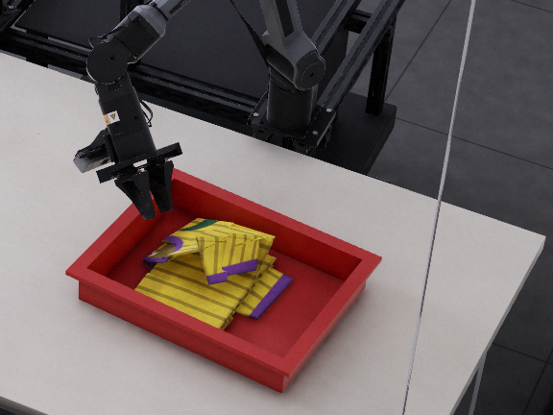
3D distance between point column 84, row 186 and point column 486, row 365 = 1.16 m
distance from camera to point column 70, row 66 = 3.27 m
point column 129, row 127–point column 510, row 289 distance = 0.64 m
